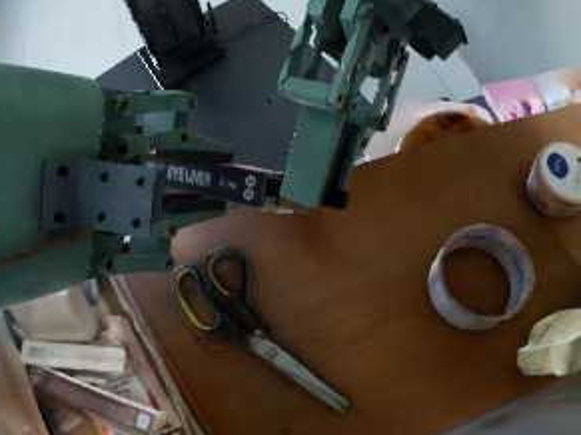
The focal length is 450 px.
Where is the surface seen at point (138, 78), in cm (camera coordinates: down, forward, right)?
(-35.4, 106.3, -38.7)

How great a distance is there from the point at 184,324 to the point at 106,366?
0.284 feet

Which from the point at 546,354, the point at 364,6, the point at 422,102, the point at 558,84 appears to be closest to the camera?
the point at 364,6

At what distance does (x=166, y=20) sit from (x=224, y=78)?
0.197 meters

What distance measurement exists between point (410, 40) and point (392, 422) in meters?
0.304

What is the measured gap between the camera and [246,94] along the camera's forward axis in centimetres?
99.3

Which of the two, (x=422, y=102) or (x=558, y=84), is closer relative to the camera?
(x=422, y=102)

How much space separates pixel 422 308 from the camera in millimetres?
390

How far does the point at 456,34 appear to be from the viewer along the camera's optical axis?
21.0 centimetres

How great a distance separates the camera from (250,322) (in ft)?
1.293

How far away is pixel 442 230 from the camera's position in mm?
419

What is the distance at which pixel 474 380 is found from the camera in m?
0.357

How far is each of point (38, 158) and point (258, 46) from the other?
3.227 feet

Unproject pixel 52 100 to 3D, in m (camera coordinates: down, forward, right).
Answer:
(-0.047, 0.153, -0.092)

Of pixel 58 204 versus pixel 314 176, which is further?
pixel 314 176

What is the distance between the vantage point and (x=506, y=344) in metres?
0.366

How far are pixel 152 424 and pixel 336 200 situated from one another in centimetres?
24.1

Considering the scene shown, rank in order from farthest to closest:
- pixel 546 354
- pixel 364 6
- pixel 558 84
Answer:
1. pixel 558 84
2. pixel 546 354
3. pixel 364 6

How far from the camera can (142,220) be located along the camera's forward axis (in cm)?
17.0

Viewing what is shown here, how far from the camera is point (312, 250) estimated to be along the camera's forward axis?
42.6cm

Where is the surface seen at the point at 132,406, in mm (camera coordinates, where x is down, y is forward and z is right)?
(152, 339, -137)

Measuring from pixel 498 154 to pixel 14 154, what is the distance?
1.462 feet

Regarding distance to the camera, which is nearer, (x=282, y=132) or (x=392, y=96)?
(x=392, y=96)
